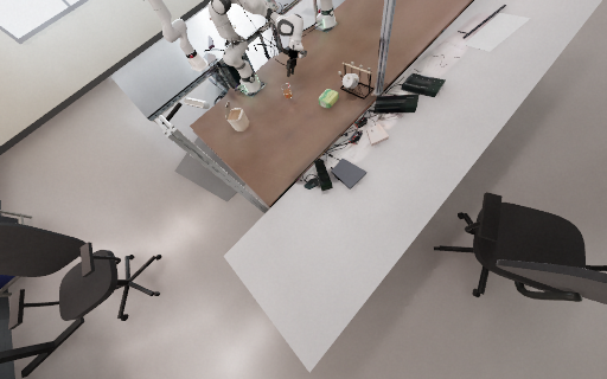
distance camera the cream bin at (240, 120)
Tell me briefly.
The cream bin at (240, 120) sits about 1.53 m away.
Tell me the distance between the camera and the small computer at (344, 168). Tell me briefly.
Looks like 1.27 m.
The big adapter at (325, 179): less than 3 m from camera? (yes/no)
yes
